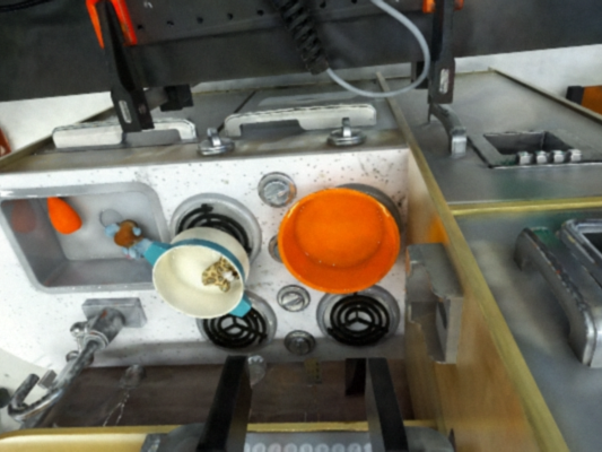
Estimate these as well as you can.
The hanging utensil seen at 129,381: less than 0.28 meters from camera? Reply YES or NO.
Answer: NO
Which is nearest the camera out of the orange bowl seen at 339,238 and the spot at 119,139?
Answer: orange bowl seen at 339,238
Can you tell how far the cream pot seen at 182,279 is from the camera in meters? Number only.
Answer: 0.638
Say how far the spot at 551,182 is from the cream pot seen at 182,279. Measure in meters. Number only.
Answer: 0.504
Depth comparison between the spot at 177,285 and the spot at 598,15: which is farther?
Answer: spot at 177,285
